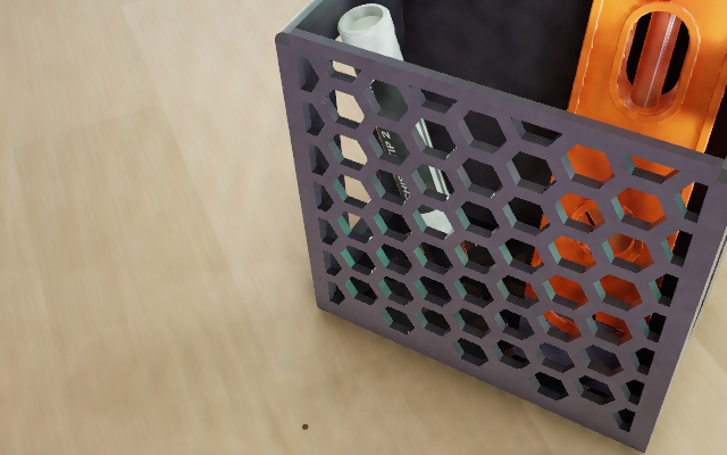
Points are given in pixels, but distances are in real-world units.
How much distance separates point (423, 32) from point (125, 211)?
167 mm

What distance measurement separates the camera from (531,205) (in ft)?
1.165

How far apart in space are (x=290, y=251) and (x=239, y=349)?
2.09 inches

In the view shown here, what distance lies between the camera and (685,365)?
0.332 meters

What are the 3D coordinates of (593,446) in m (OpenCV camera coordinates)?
(0.081, 0.077, 0.312)

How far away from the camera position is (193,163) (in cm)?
42.4

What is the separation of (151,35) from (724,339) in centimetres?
33.9

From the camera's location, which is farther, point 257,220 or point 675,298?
point 257,220

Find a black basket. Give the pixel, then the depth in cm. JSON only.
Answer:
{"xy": [470, 60], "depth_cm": 32.1}

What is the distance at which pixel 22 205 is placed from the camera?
0.411 metres

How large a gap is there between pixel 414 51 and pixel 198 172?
0.449 feet

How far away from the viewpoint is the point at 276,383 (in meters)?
0.337

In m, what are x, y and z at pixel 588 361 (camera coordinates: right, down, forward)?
(0.075, 0.044, 0.293)

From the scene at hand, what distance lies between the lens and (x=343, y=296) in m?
0.354

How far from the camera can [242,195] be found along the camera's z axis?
16.04 inches

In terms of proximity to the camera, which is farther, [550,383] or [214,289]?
[214,289]

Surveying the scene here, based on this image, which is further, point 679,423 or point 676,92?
point 679,423

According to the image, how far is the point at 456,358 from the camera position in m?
0.331
